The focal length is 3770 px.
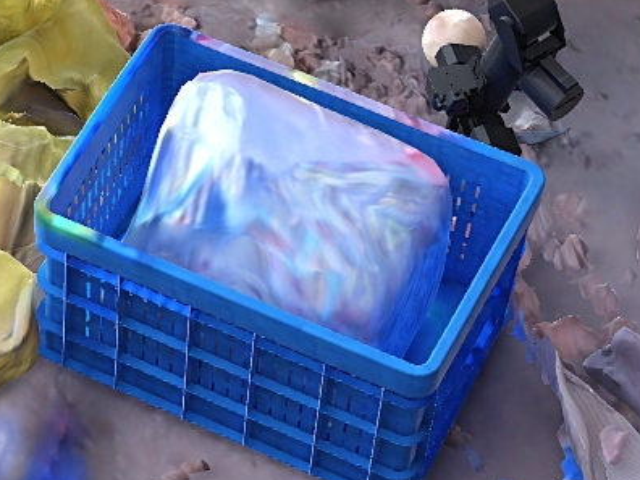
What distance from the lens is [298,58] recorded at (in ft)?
16.253

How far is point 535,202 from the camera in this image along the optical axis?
14.657 feet

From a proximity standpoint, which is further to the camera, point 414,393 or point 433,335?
point 433,335

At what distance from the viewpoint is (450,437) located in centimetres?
456.9

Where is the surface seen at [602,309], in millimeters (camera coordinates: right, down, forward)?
(352, 87, 4719)

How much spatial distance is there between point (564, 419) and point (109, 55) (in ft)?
2.562

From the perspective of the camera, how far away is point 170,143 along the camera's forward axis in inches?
176.93

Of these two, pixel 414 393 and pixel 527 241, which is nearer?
pixel 414 393

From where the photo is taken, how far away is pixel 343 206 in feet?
14.547

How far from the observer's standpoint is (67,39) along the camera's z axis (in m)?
4.839

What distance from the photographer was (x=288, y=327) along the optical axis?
14.144 ft

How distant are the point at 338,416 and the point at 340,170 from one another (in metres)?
0.294

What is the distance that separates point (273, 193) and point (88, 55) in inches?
19.81

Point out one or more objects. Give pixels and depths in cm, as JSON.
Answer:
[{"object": "blue plastic crate", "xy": [181, 296], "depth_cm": 436.1}]

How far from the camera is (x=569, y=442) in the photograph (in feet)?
14.876

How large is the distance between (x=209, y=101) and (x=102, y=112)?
12.8 centimetres

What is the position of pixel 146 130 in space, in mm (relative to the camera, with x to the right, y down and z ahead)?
(-217, -137, 4700)
